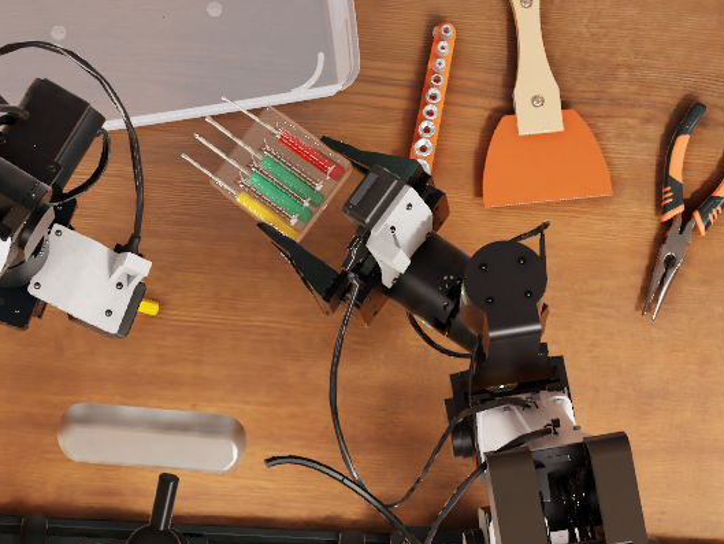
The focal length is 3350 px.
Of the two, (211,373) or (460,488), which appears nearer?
(460,488)

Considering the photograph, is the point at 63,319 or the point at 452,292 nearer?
the point at 452,292

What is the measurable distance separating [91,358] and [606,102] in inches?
17.11

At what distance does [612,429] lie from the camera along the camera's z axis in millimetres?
2508

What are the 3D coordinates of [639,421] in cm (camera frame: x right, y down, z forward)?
(20.8, 11.2, 250.9)

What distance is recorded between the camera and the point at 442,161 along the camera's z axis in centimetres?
253.0

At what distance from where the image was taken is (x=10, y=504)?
8.158 feet

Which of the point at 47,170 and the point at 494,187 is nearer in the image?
the point at 47,170

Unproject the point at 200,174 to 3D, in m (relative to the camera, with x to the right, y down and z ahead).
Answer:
(-0.122, -0.073, 2.522)

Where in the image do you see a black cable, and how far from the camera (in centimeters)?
(301, 461), 159.0 centimeters

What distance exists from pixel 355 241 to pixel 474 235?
0.260 m

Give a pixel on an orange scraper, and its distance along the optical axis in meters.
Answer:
(539,167), 2.517 meters

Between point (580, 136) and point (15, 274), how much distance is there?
1.534 feet

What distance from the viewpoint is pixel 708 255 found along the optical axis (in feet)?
8.290

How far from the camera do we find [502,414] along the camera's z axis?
7.322 feet

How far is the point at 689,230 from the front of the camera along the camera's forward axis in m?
2.515

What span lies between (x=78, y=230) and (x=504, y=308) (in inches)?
16.17

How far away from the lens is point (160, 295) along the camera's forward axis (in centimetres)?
251.0

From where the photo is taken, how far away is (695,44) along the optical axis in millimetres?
2547
